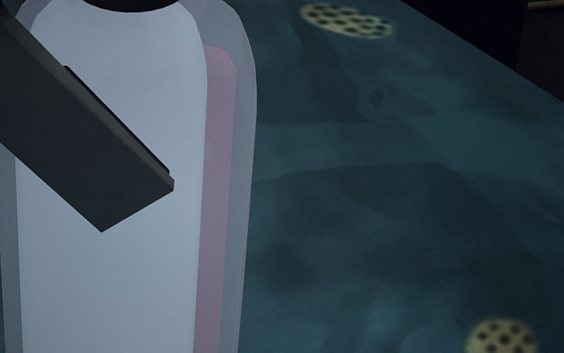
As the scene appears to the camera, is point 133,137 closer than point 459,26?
Yes

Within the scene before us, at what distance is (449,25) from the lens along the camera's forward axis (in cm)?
97.2

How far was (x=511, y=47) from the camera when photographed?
1003mm

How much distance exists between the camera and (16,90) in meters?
0.434

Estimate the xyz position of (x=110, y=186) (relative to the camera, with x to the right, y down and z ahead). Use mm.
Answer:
(-43, 3, 455)

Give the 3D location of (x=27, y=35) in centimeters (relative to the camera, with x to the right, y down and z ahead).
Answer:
(-6.0, -3.3, 43.0)

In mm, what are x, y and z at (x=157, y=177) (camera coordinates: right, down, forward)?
(-31, 0, 453)

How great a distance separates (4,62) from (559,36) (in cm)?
71.5

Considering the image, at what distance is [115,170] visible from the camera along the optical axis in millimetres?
451

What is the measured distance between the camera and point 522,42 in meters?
1.095

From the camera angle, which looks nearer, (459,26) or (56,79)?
(56,79)

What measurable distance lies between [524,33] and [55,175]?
2.252 feet

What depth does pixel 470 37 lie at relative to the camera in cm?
98.4

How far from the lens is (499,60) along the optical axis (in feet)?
3.299

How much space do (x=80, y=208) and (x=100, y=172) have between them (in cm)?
1.3

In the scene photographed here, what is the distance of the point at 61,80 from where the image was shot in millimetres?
434

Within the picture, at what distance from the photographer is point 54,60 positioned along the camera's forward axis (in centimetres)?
43.5

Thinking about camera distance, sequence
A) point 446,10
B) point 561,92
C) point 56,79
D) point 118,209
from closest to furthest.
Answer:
point 56,79 → point 118,209 → point 446,10 → point 561,92

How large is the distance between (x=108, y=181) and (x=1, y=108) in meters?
0.034

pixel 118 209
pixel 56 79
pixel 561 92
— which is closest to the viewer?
pixel 56 79

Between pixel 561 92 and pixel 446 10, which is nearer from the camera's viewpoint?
pixel 446 10
